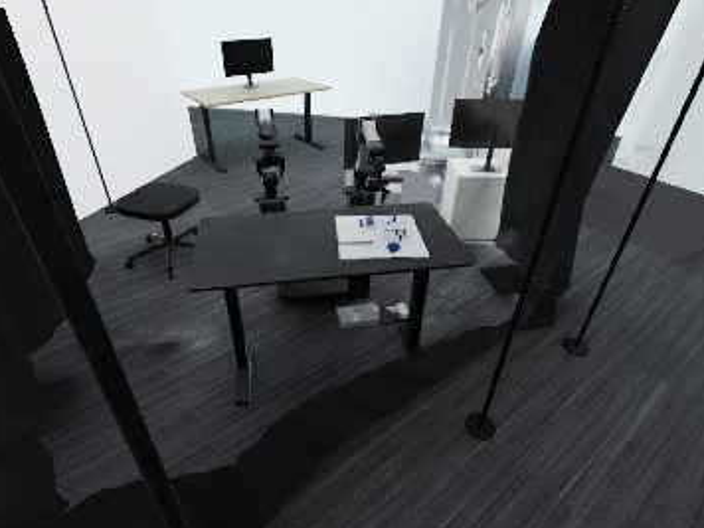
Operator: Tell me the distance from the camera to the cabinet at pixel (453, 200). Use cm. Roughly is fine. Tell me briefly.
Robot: About 320 cm from the camera.
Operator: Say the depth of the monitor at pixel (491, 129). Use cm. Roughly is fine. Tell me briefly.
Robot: Looks like 299 cm.
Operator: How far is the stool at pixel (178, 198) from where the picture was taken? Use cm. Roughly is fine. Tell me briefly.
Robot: Its depth is about 282 cm.
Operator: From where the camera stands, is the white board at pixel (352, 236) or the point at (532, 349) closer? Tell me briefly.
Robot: Pretty sure it's the white board at pixel (352, 236).
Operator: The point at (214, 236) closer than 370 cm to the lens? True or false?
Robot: True.
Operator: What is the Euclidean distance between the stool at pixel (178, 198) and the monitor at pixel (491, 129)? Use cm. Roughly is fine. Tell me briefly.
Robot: My estimate is 225 cm.
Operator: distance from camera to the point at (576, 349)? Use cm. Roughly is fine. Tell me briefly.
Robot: Around 240 cm.
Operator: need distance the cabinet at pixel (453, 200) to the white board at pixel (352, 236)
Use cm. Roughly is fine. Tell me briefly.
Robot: It comes to 156 cm.
